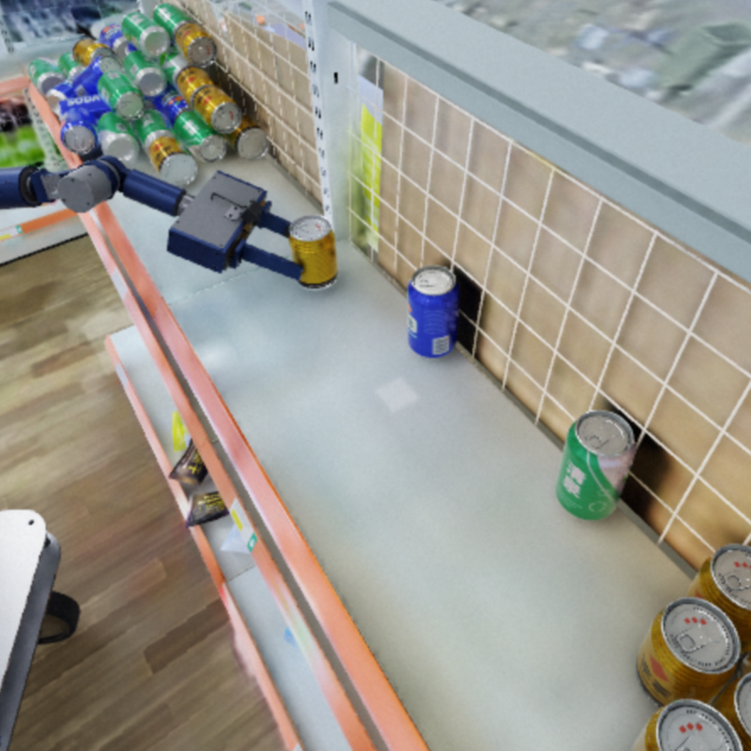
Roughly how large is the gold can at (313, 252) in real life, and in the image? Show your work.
True size ≈ 10.9 cm
Opposite edges: (309, 214), (317, 290)
Size in the image = √((317 − 309)² + (290 − 214)²) = 76 px
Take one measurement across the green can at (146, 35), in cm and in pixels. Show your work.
True size ≈ 11.3 cm
Opposite edges: (125, 17), (166, 52)
Size in the image = √((166 − 125)² + (52 − 17)²) = 54 px
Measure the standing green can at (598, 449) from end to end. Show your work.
True size ≈ 11.8 cm
Opposite edges: (577, 516), (611, 412)
Size in the image = √((611 − 577)² + (516 − 412)²) = 109 px
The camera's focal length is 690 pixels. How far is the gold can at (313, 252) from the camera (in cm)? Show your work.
Distance = focal length × true size / size in the image = 690 × 10.9 / 76 = 99.0 cm
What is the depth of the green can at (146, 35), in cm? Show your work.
Distance = focal length × true size / size in the image = 690 × 11.3 / 54 = 144.4 cm
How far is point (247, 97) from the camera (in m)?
1.332
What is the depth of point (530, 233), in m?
0.738
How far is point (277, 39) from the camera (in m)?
1.100
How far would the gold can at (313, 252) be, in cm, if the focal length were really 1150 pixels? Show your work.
Distance = focal length × true size / size in the image = 1150 × 10.9 / 76 = 164.9 cm
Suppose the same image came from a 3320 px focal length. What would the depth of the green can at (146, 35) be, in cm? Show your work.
Distance = focal length × true size / size in the image = 3320 × 11.3 / 54 = 694.7 cm
